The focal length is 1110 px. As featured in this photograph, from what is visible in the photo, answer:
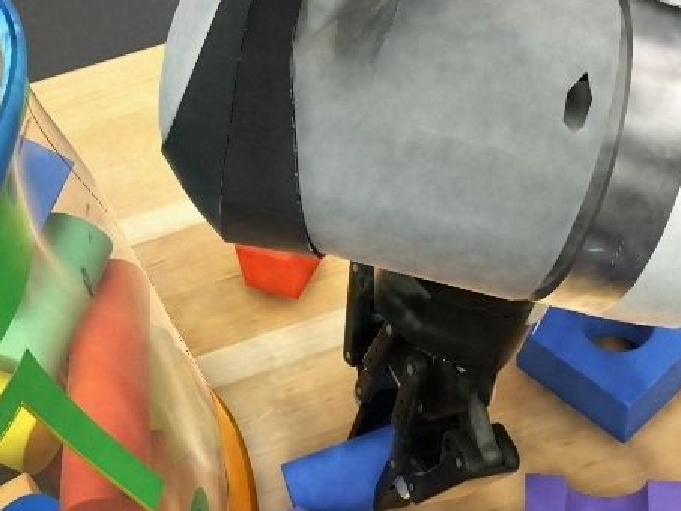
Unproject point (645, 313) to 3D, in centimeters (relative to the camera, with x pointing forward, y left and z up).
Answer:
(31.2, -8.5, -1.6)

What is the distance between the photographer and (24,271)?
364 mm

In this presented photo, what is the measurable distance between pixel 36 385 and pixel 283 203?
0.441 feet

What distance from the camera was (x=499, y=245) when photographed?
0.291m

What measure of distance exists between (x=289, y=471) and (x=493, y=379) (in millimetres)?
131

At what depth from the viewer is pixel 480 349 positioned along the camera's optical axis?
45.8cm

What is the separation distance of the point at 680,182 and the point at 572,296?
1.78 inches

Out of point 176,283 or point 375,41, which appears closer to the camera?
point 375,41

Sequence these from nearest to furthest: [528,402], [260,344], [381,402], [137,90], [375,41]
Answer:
[375,41], [381,402], [528,402], [260,344], [137,90]

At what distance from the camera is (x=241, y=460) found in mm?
594

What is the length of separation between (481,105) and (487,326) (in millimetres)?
188

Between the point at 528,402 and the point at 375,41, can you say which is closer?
the point at 375,41

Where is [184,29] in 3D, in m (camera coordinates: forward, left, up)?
(0.289, 0.041, 0.059)

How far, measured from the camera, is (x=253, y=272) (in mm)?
675

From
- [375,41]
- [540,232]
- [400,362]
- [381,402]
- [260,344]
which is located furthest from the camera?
[260,344]

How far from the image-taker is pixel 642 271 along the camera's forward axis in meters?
0.294

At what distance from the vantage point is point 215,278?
697mm

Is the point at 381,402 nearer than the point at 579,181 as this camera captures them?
No

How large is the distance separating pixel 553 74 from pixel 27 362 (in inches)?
7.73

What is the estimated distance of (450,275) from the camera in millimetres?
308

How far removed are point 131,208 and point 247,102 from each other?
0.495m

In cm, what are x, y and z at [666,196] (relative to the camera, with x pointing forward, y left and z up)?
(28.3, -8.3, 1.5)

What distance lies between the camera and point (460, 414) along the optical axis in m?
0.481
